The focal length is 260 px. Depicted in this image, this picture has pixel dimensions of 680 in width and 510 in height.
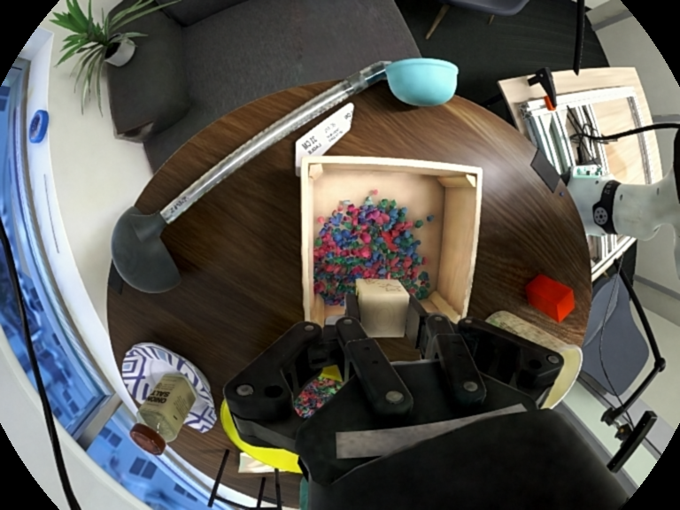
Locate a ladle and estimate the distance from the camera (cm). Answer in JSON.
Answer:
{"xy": [140, 254], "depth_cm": 16.4}

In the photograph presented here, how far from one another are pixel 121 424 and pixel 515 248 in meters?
1.155

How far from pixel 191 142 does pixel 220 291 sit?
154 mm

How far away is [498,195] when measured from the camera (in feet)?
0.769

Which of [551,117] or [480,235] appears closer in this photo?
[480,235]

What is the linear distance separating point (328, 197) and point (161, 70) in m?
0.870

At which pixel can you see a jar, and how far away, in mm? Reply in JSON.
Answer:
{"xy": [167, 397], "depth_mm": 222}

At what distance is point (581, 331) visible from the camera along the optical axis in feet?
0.957

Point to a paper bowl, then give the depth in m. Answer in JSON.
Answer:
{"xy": [145, 362], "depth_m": 0.259}

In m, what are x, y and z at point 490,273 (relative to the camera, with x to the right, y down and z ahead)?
(0.166, 0.020, 0.255)

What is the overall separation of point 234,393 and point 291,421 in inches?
0.81

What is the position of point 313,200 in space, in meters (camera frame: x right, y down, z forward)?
(-0.023, -0.048, 0.224)

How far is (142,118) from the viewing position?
60.9 cm

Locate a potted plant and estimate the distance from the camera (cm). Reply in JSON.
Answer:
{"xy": [124, 56], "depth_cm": 47.3}

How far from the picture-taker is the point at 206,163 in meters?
0.216

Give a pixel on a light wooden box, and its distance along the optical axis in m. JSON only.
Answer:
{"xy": [455, 243], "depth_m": 0.210}

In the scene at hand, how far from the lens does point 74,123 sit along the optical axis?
1.395ft

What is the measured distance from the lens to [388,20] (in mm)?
704

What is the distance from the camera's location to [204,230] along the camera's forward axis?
0.758ft

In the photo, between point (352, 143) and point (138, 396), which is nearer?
point (352, 143)

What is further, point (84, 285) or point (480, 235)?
point (84, 285)

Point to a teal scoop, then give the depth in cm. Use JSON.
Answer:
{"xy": [414, 86], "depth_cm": 16.3}

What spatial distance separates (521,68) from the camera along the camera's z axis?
3.467 ft
